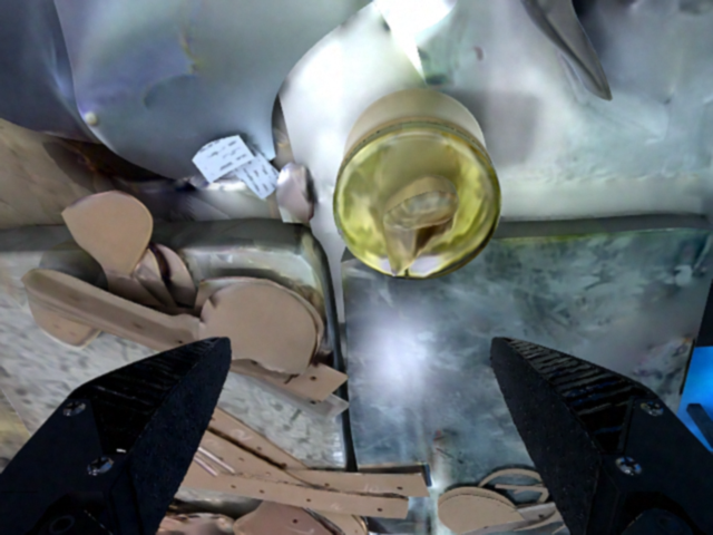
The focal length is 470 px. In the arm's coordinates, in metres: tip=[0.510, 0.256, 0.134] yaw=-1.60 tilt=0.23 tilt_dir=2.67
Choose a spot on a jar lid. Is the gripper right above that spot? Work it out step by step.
Jar lid: at (436, 176)
Where the gripper would land: (372, 239)
Offset right in the image ≈ 0.029 m
Offset up in the image ≈ 0.040 m
Image right, in the arm's axes = (cos(yaw), sin(yaw)) = (cos(-1.60), sin(-1.60)) = (-0.029, -1.000)
Image up, in the arm's axes = (-sin(yaw), cos(yaw)) = (1.000, -0.029)
Move = offset right × image right + offset up × image up = 0.029 × (-0.029, -1.000) + 0.040 × (1.000, -0.029) = (0.039, -0.030) m
New position = tip + move = (0.510, 0.256) + (0.039, -0.030) = (0.549, 0.226) m
Distance to move = √(0.039² + (-0.030)²) = 0.049 m
Lined up (within 0.02 m)? 0.049 ≥ 0.02, so no
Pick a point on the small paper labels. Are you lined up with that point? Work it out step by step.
Small paper labels: at (259, 168)
Where the gripper would land: (372, 239)
Offset right in the image ≈ -0.083 m
Offset up in the image ≈ 0.006 m
Image right, in the arm's axes = (cos(yaw), sin(yaw)) = (cos(-1.60), sin(-1.60)) = (-0.029, -1.000)
Image up, in the arm's axes = (-sin(yaw), cos(yaw)) = (1.000, -0.029)
Move = offset right × image right + offset up × image up = -0.083 × (-0.029, -1.000) + 0.006 × (1.000, -0.029) = (0.008, 0.083) m
New position = tip + move = (0.510, 0.256) + (0.008, 0.083) = (0.518, 0.339) m
Distance to move = √(0.008² + 0.083²) = 0.083 m
Lined up (within 0.02 m)? 0.083 ≥ 0.02, so no
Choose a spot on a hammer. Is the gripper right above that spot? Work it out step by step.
Hammer: at (548, 15)
Where the gripper would land: (372, 239)
Offset right in the image ≈ 0.079 m
Offset up in the image ≈ 0.100 m
Image right, in the arm's axes = (cos(yaw), sin(yaw)) = (cos(-1.60), sin(-1.60)) = (-0.029, -1.000)
Image up, in the arm's axes = (-sin(yaw), cos(yaw)) = (1.000, -0.029)
Move = offset right × image right + offset up × image up = 0.079 × (-0.029, -1.000) + 0.100 × (1.000, -0.029) = (0.098, -0.082) m
New position = tip + move = (0.510, 0.256) + (0.098, -0.082) = (0.608, 0.174) m
Distance to move = √(0.098² + (-0.082)²) = 0.128 m
Lined up (within 0.02 m)? 0.128 ≥ 0.02, so no
